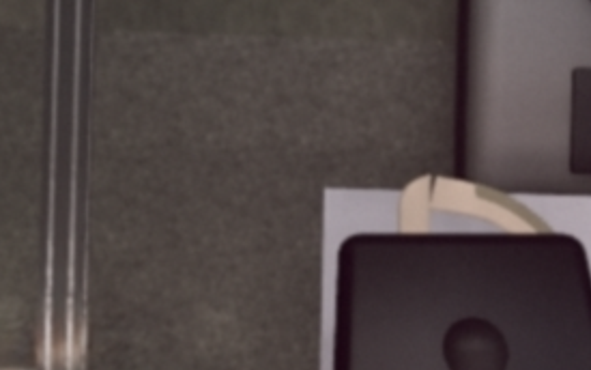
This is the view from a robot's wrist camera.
the point at (557, 106) depth from viewpoint - 631 millimeters
how much farther the point at (121, 231) is than the point at (437, 259) - 860 millimeters
the point at (132, 229) camera range - 927 millimeters
depth of the point at (278, 72) - 926 millimeters
the point at (130, 44) observed depth - 982 millimeters
